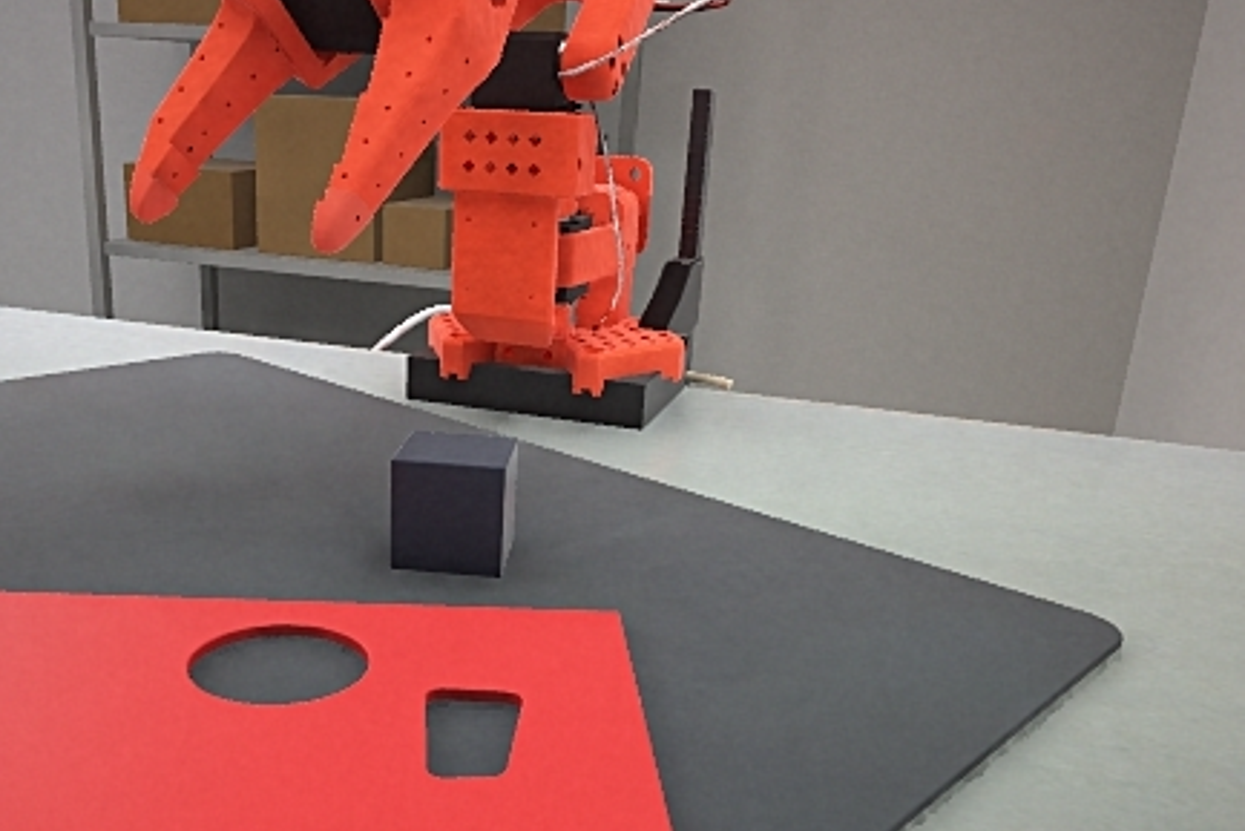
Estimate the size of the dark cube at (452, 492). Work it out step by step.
Real size ≈ 3.9 cm
Edge pixels: (449, 574), (455, 434)
Size in the image = √((455 − 449)² + (574 − 434)²) = 140 px
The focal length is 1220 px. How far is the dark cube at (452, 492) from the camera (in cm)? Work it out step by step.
Distance = focal length × real size ÷ size in the image = 1220 × 3.9 ÷ 140 = 34.0 cm
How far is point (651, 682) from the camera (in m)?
0.265
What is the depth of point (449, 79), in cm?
30.9
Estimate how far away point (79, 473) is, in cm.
38.4
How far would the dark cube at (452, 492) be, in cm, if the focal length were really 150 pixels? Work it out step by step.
Distance = focal length × real size ÷ size in the image = 150 × 3.9 ÷ 140 = 4.2 cm
